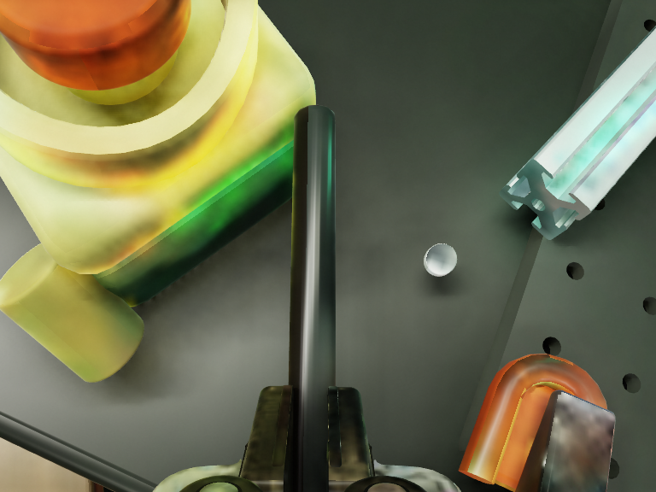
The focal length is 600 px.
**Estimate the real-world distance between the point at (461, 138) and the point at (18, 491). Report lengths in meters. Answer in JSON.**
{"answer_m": 0.299}

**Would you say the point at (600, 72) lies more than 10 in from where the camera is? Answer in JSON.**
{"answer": false}

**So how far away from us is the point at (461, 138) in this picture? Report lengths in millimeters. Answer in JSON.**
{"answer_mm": 210}

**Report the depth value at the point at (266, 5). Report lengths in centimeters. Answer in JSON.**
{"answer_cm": 21.8}

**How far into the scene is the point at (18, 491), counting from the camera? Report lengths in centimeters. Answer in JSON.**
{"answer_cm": 32.7}

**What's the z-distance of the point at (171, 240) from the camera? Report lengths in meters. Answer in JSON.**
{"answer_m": 0.153}

